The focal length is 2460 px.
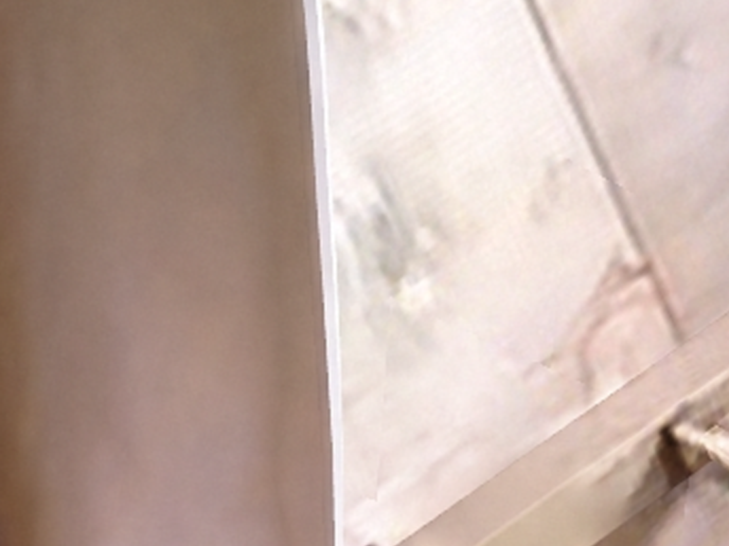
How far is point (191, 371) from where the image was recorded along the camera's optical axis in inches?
3.70

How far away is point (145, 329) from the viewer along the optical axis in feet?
0.312

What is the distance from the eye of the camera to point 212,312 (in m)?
0.093

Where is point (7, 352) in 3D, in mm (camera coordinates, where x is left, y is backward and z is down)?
(15, -102, 3)

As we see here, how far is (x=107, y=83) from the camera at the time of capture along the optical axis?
0.095 m

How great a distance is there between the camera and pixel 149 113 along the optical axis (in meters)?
0.094

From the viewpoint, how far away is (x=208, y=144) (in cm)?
9.2

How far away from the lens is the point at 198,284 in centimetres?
9.4

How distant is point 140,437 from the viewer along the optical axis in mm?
95

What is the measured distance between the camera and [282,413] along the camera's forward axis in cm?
9.2
